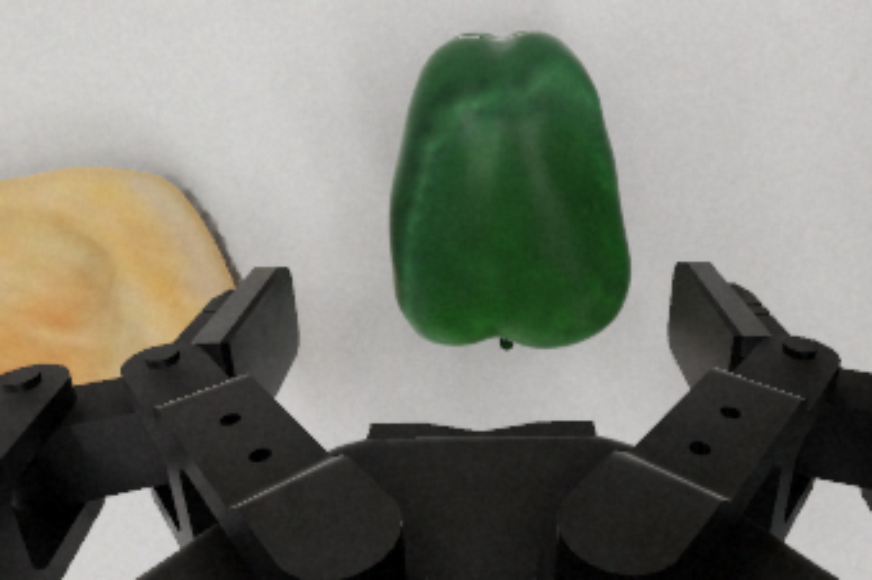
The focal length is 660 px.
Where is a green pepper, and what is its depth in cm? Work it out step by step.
Position in the image: (488, 116)
Edges: (499, 36), (513, 343)
Apparent size = √((513 - 499)² + (343 - 36)²) = 307 px
Real size ≈ 8.8 cm
Depth = focal length · real size / apparent size = 660 · 8.8 / 307 = 18.9 cm
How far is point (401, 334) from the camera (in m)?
0.26
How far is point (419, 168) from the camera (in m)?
0.18
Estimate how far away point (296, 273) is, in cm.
25.0
